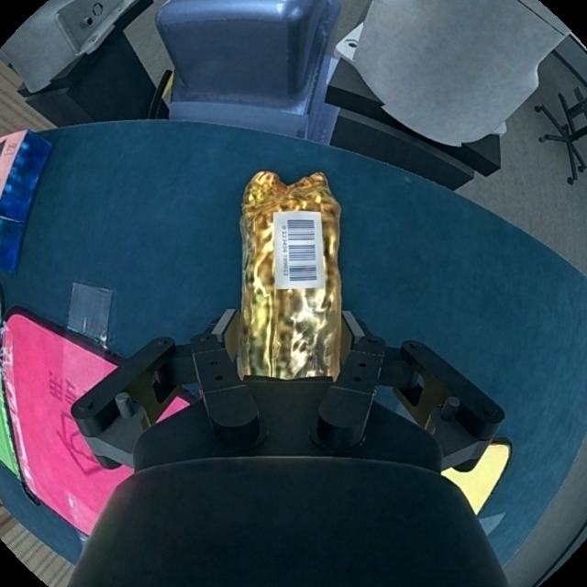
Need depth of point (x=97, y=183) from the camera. 17.8 cm
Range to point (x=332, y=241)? 13.3 cm
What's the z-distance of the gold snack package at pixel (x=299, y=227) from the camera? 13.1 cm
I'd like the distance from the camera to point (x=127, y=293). 17.8 cm
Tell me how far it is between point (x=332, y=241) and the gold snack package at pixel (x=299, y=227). 1.9 cm
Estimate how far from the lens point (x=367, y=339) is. 11.2 cm
